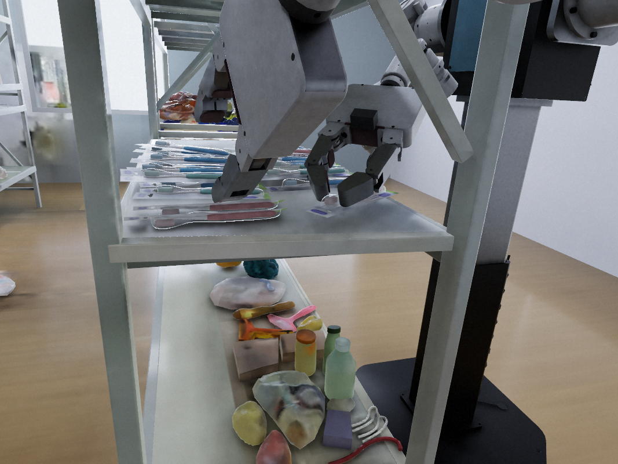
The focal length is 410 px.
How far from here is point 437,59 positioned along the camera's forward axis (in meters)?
0.862

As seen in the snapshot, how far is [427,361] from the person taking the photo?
675mm

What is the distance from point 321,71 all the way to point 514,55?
1.072 ft

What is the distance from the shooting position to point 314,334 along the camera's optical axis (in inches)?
39.52

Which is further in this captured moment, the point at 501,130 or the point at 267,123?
the point at 501,130

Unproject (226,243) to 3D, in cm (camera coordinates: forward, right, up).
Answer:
(47.9, -9.8, -1.4)

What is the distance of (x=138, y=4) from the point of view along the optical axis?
0.970 meters

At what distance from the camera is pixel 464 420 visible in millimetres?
1203

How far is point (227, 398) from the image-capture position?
0.922 meters

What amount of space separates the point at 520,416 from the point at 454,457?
30.5 centimetres

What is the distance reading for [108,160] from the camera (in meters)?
0.413

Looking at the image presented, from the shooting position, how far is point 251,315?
1.232 m

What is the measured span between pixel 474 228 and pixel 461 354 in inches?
26.08

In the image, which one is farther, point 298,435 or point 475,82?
point 298,435

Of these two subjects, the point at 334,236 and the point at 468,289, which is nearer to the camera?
the point at 334,236

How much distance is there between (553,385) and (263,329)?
1429 mm

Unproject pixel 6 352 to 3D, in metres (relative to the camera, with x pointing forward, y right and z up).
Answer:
(1.799, -1.362, -0.543)
